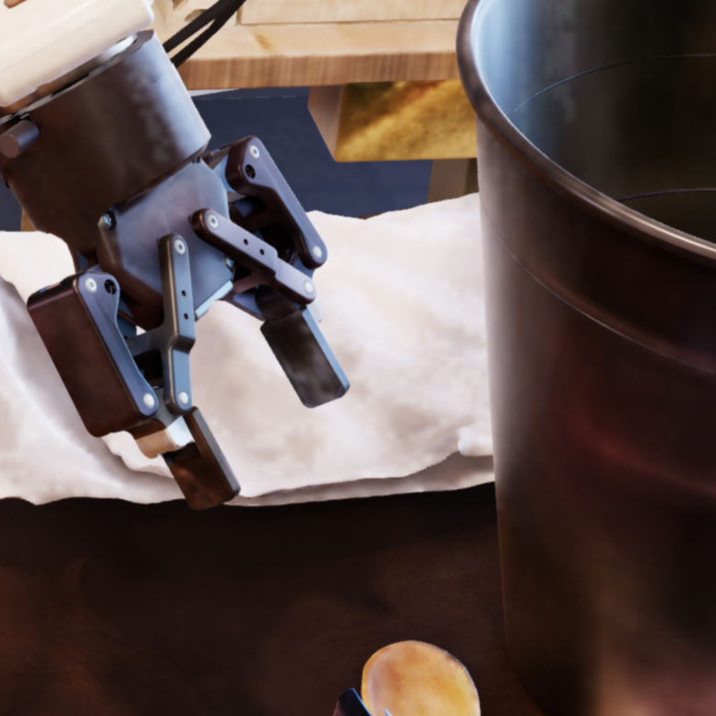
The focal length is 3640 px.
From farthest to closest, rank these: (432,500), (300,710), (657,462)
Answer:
(432,500) → (300,710) → (657,462)

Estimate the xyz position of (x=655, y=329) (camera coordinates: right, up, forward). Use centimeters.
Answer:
(10.5, 1.0, 129.0)

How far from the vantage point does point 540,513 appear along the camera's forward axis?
4.577ft

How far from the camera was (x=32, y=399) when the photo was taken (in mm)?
1577

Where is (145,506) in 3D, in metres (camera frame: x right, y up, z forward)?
(-0.091, -0.063, 1.552)

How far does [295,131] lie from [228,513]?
145.0 centimetres

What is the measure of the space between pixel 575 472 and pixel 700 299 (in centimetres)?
11.6

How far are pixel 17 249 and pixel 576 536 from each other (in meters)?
0.386

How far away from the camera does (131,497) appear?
1.491m

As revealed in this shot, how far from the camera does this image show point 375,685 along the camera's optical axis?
1453 millimetres

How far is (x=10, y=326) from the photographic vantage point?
5.343 feet

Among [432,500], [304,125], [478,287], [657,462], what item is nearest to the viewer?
[657,462]

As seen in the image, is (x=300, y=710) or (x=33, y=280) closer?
(x=300, y=710)

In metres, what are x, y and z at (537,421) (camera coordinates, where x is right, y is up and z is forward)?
(0.067, -0.024, 1.368)

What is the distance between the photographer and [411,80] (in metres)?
1.956

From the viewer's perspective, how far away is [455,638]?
150.0cm

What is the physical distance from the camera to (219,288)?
138.1 cm

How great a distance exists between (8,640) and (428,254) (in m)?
0.343

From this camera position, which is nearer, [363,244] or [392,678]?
[392,678]

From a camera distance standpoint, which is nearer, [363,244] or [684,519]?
[684,519]

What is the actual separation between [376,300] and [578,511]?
333 millimetres

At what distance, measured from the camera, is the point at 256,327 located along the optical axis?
5.391 ft

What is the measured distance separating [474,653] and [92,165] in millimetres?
288
